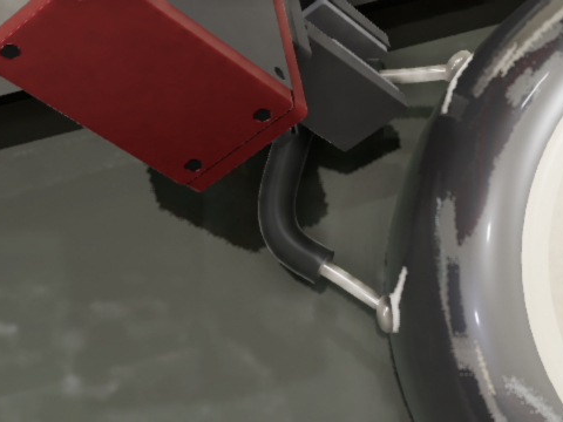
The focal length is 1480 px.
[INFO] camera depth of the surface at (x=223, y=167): 42.6 centimeters.
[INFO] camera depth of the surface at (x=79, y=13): 37.4 centimeters.
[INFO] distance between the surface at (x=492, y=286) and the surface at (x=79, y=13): 14.8 centimeters.
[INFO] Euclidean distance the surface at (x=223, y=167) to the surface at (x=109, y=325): 13.8 centimeters.
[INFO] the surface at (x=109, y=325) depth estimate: 54.5 centimeters.
